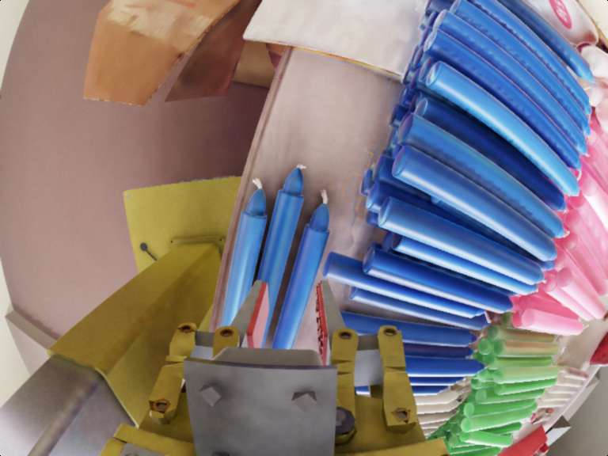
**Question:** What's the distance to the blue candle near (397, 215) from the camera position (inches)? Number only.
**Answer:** 7

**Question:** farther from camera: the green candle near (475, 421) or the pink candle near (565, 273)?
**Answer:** green candle

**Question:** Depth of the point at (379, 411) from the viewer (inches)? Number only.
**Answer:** 3

